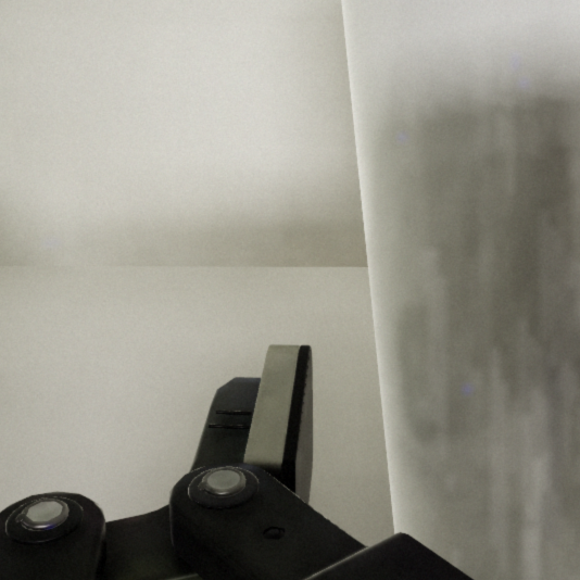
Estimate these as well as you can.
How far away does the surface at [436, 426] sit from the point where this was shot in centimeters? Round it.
roughly 13 centimeters

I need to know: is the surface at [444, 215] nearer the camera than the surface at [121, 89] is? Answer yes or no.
yes

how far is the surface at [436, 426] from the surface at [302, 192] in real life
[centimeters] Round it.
roughly 21 centimeters

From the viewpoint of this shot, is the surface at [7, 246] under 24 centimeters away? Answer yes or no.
no

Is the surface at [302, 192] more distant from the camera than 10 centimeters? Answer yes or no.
yes

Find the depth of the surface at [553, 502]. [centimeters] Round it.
roughly 12 centimeters

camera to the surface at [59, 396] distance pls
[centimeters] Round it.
roughly 26 centimeters

